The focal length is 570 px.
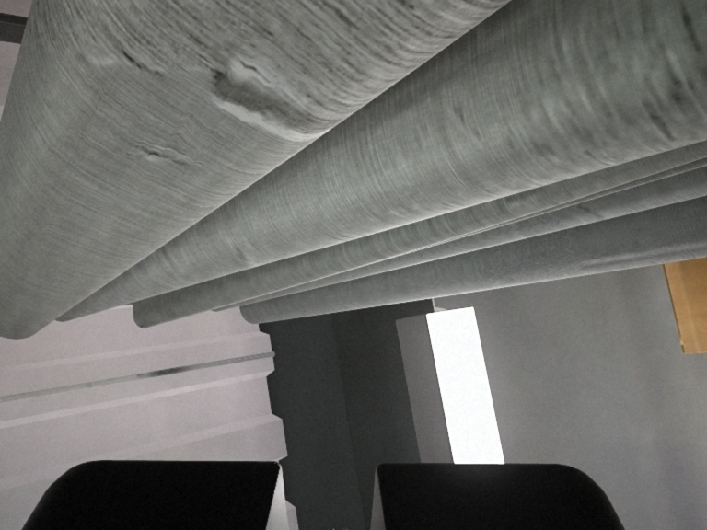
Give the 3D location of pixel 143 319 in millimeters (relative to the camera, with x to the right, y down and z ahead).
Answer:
(-331, 86, 893)

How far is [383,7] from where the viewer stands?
16.0cm

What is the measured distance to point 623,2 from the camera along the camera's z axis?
16.4 cm

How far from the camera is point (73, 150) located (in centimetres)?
28.8

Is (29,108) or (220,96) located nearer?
(220,96)

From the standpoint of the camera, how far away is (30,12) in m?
0.265

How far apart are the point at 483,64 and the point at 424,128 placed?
0.035 metres

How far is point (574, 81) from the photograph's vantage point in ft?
0.588

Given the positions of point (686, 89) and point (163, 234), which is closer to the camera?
point (686, 89)

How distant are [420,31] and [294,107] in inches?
2.42

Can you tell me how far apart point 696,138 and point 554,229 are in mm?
311

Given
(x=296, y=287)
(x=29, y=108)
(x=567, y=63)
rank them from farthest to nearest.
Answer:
(x=296, y=287) → (x=29, y=108) → (x=567, y=63)

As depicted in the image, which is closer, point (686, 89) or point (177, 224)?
point (686, 89)

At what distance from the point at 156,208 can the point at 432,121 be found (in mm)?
173

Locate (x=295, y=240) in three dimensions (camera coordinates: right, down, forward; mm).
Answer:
(-34, -14, 336)

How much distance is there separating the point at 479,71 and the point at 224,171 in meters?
0.125

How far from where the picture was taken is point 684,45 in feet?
0.506

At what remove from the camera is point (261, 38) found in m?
0.183

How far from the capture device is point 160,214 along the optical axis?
32.8 centimetres

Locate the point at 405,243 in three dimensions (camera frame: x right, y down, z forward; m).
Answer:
(0.037, -0.016, 0.408)

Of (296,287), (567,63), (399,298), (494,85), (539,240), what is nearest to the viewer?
(567,63)

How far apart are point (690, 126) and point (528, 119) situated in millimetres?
49

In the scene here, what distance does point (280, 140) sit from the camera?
0.764 ft
